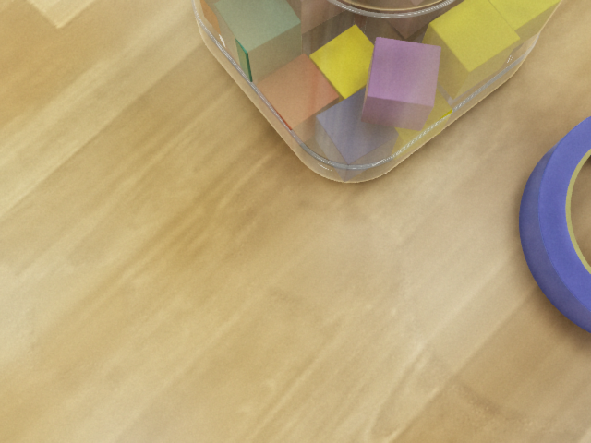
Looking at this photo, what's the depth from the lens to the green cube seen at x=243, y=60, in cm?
25.3 cm
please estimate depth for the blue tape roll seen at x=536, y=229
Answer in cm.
25.9 cm
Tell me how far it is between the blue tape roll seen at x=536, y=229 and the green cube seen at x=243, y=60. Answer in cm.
13.8 cm
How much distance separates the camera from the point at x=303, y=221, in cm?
28.2 cm
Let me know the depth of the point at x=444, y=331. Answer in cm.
27.0 cm
